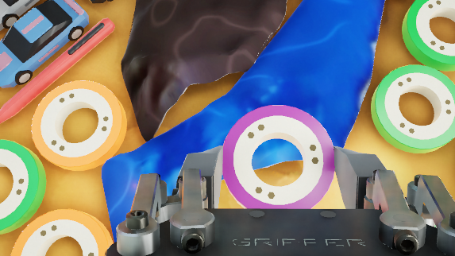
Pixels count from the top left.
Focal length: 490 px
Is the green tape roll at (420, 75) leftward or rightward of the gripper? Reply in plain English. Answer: With the gripper as reference, the green tape roll at (420, 75) sits to the right.
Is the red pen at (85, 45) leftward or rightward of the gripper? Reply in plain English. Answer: With the gripper as reference, the red pen at (85, 45) sits to the left.
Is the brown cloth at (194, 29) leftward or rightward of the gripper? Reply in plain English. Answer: With the gripper as reference, the brown cloth at (194, 29) sits to the left.
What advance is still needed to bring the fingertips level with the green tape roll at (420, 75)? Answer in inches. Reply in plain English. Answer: The gripper's remaining advance to be level with the green tape roll at (420, 75) is 2.7 in.
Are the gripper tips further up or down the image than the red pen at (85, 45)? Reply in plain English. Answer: The gripper tips are further down in the image.
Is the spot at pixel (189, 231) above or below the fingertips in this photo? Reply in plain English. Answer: In the photo, the spot at pixel (189, 231) is below the fingertips.
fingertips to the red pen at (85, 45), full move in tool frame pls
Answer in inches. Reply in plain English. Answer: The fingertips will meet the red pen at (85, 45) after a gripper-frame move of 4.6 in to the left, 1.7 in up and 3.2 in forward.
